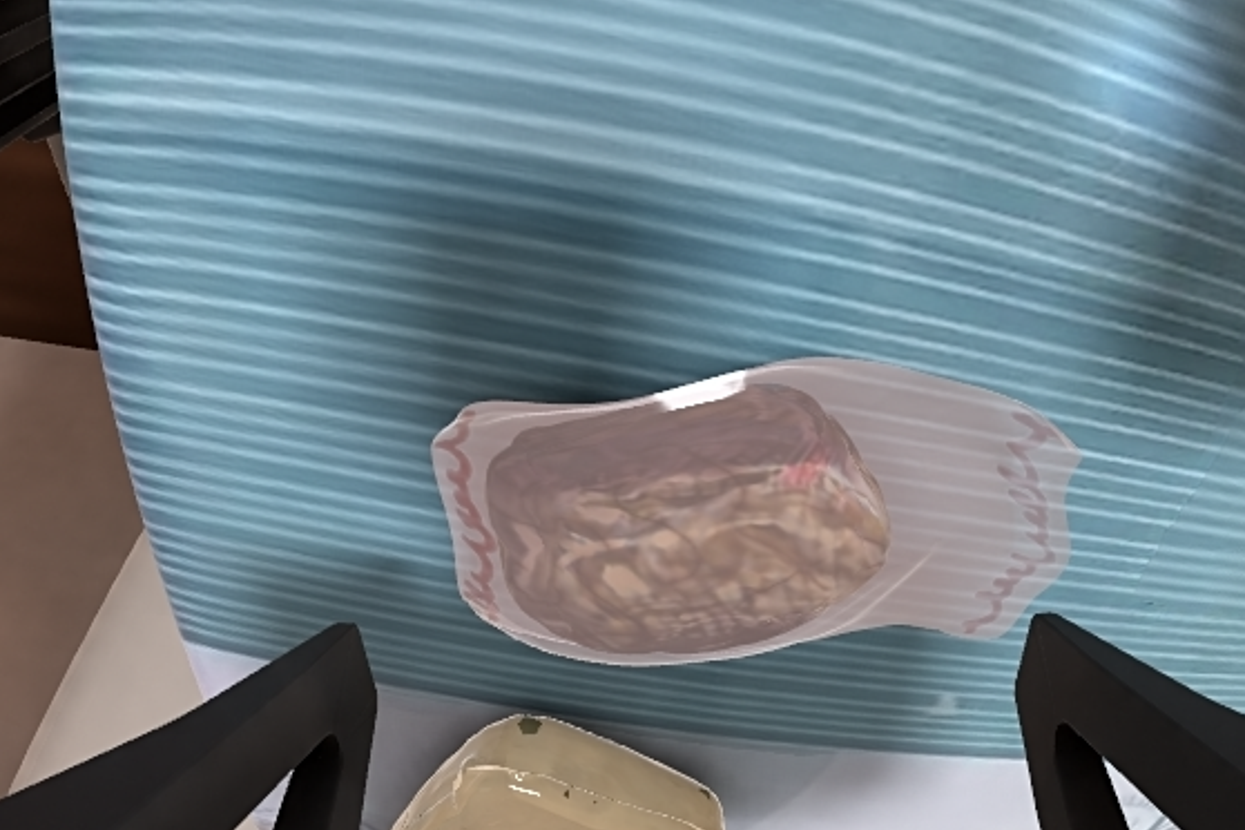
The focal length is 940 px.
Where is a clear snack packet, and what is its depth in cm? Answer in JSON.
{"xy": [659, 491], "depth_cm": 12.6}
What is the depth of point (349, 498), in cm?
14.6
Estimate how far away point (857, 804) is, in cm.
20.4
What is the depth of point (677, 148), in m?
0.112
